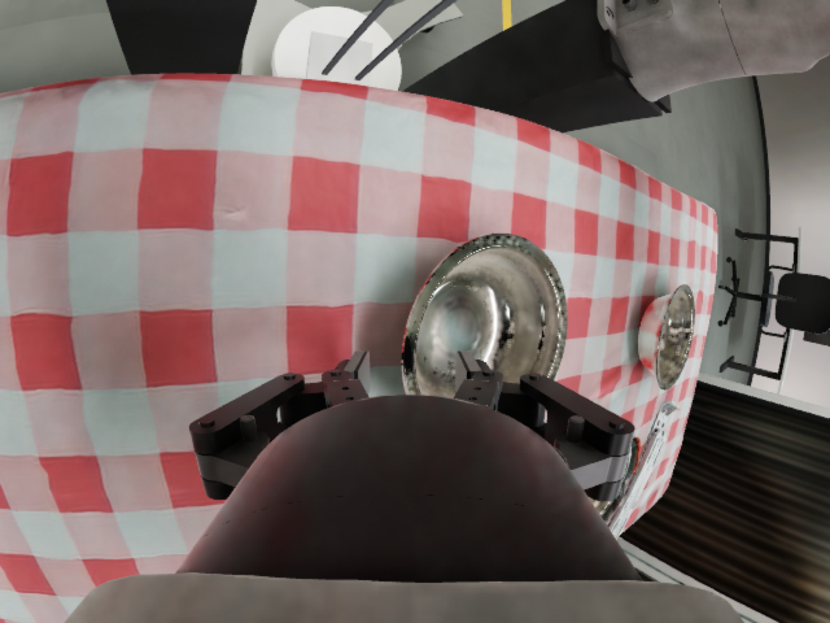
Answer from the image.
The point at x=424, y=205 lies ahead of the gripper tips, along the gripper axis, by 5 centimeters.
The gap between the jaw tips and the point at x=634, y=391 is about 38 centimeters.
I can touch the point at x=506, y=229 with my fingertips by moving 7 centimeters right, 8 centimeters up and 9 centimeters forward.
In the wrist camera image, pointing straight at the point at x=424, y=205 requires the gripper to move up.
